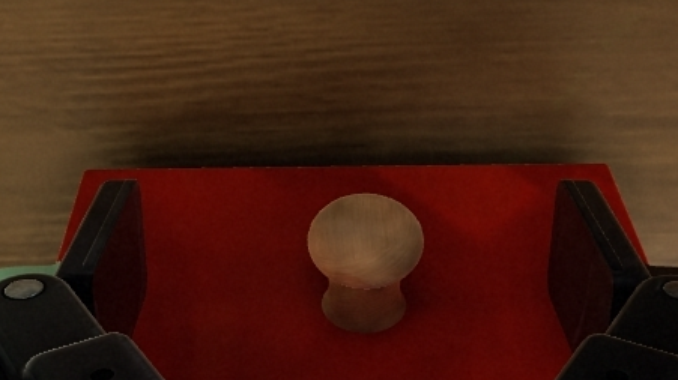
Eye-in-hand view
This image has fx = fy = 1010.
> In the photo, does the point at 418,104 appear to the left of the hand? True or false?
False
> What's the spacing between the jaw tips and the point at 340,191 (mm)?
31 mm
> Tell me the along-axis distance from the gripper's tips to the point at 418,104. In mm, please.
46 mm
